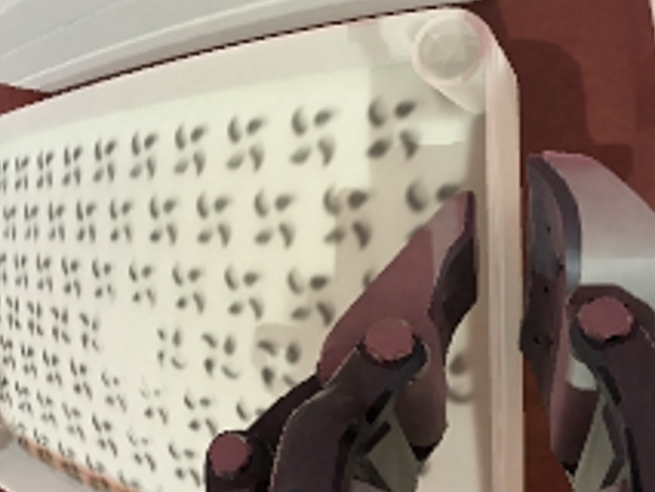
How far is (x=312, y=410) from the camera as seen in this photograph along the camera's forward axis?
0.232 ft

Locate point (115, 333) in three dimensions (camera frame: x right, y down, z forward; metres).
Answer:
(-0.092, 0.037, 0.222)

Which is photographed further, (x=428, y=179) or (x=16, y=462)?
(x=16, y=462)

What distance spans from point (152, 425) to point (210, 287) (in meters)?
0.071

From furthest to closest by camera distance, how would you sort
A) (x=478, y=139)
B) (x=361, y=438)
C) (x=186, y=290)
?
1. (x=186, y=290)
2. (x=478, y=139)
3. (x=361, y=438)

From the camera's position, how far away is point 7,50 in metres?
0.248

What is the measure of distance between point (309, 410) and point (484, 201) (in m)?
0.089

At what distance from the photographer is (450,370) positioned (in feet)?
0.483

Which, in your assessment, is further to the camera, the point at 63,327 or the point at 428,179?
the point at 63,327

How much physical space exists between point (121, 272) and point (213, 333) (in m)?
0.055

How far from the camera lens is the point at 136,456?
8.73 inches

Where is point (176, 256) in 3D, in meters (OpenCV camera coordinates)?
(-0.056, 0.004, 0.200)

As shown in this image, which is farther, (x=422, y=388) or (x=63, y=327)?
(x=63, y=327)

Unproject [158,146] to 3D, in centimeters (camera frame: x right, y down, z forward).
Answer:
(-6.6, -3.6, 20.4)

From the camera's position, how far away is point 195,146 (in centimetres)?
19.4

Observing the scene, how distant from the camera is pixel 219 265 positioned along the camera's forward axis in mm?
188

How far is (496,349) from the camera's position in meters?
0.112

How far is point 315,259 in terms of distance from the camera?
0.168m

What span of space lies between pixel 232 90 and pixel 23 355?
195mm

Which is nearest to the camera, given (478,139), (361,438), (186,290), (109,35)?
(361,438)

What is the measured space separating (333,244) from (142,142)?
0.096m

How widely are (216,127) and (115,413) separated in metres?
0.132

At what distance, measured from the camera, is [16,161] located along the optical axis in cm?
26.7
